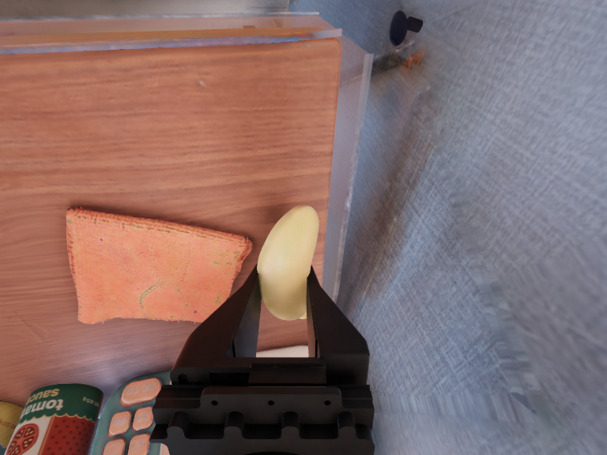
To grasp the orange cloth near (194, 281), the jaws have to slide left.
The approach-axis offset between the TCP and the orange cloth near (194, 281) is 0.026 m.
